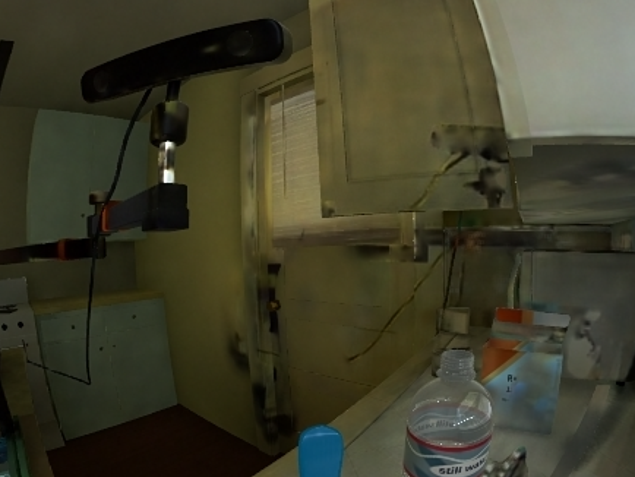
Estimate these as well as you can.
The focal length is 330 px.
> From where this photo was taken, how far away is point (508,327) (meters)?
Roughly 0.435 meters.
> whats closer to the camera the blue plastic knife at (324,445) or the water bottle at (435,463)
The blue plastic knife.
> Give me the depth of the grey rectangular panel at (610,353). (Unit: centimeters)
Roughly 41.3 centimeters.
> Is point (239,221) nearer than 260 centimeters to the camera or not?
Yes.
